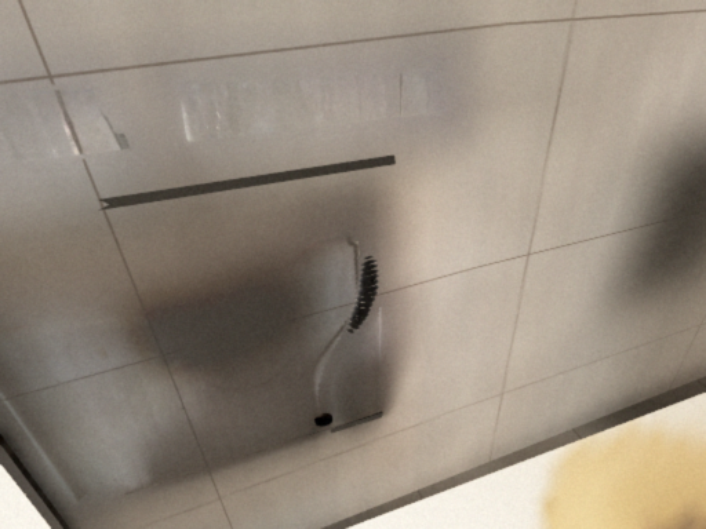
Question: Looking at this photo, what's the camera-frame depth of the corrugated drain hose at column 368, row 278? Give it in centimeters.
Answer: 60.3 centimeters

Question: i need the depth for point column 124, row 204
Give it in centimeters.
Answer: 44.8 centimeters

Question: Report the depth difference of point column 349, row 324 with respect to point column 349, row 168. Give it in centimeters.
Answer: 12.2 centimeters

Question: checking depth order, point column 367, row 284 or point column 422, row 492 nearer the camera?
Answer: Point column 367, row 284

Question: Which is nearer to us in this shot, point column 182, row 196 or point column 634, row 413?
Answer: Point column 182, row 196

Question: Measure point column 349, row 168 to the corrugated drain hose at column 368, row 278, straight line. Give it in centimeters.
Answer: 16.4 centimeters

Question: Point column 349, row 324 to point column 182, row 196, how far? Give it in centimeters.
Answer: 29.9 centimeters

